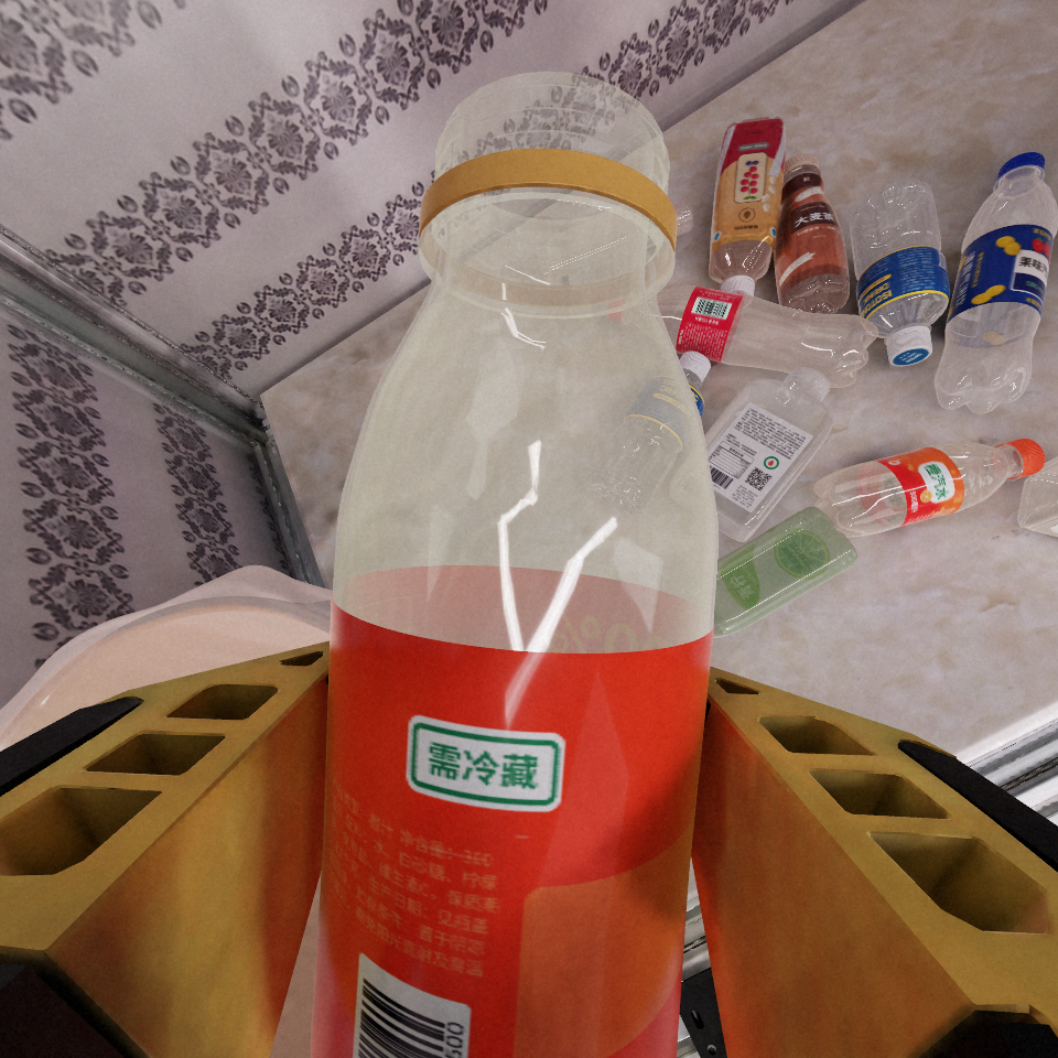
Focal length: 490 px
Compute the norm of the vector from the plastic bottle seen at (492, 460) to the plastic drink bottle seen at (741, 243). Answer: 534 millimetres.
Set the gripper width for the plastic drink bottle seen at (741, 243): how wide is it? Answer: 62 millimetres.
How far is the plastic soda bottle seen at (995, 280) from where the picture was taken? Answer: 395 millimetres.
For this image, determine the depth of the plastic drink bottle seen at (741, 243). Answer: 465 millimetres.
